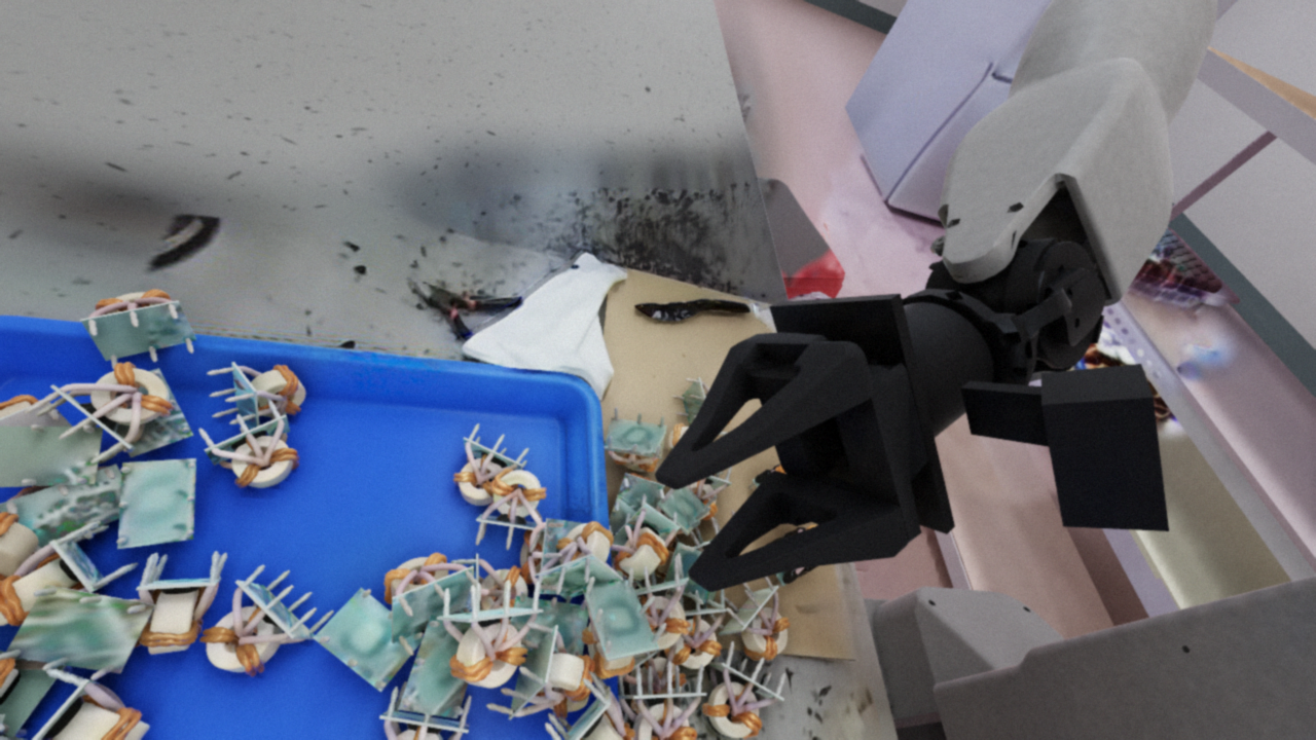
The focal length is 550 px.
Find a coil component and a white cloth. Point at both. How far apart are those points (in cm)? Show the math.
Coil component: pixel (175, 601), depth ≈ 22.9 cm
White cloth: pixel (561, 338), depth ≈ 38.8 cm
Difference across the image ≈ 18.0 cm
Depth difference = 38.8 - 22.9 = 15.9 cm
Total distance = sqrt(difference across the image^2 + depth difference^2) = sqrt(18.0^2 + 15.9^2) = 24.0 cm
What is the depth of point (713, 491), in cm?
35.3
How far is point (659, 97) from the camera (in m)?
0.71
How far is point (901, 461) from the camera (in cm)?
21.2
